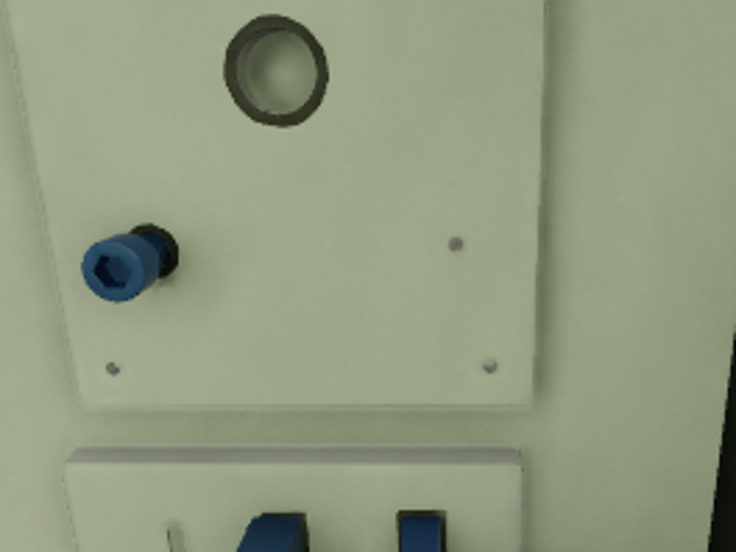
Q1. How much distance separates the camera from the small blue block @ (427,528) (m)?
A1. It's roughly 0.158 m from the lens.

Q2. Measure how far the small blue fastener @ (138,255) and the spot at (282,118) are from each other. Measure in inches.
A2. I get 1.6 in.

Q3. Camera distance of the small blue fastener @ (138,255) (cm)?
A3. I'd estimate 13.2 cm.

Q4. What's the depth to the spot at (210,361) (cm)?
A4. 15.7 cm or so.

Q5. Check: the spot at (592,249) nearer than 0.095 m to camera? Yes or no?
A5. no

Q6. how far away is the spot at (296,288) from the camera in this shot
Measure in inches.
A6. About 5.9 in.

